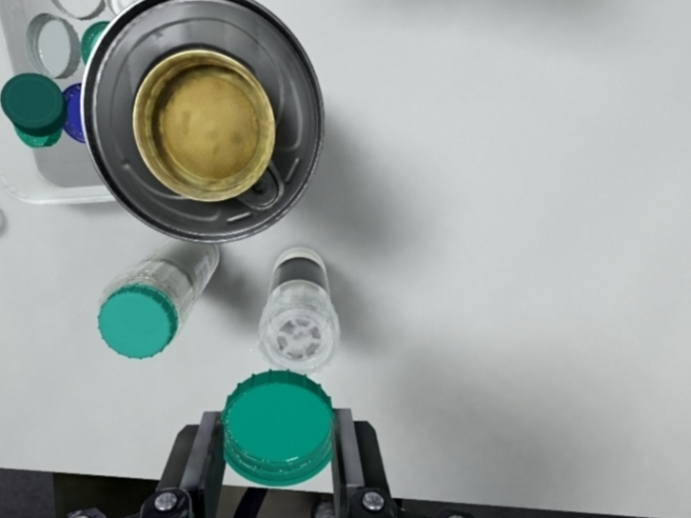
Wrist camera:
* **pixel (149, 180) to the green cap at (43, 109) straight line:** 21.5 cm
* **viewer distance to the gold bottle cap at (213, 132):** 13.8 cm
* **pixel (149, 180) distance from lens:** 14.4 cm
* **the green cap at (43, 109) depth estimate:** 29.0 cm
